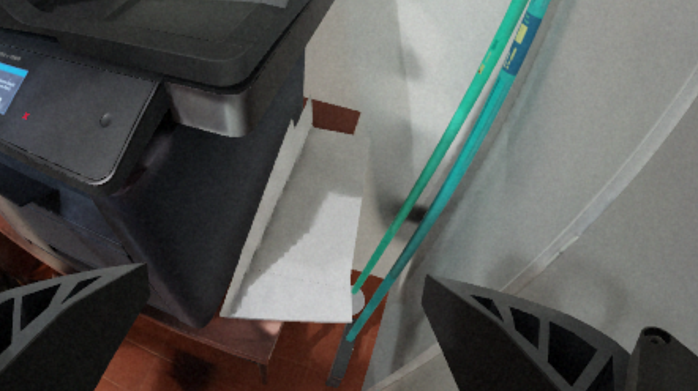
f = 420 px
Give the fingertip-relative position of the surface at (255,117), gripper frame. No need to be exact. 0.03 m left; 0.03 m up; 0.22 m forward
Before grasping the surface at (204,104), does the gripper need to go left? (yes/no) yes
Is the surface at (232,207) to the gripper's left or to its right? left
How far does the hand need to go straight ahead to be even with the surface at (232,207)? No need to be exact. 0.39 m
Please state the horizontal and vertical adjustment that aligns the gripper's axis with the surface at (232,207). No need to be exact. 0.07 m left; 0.11 m down
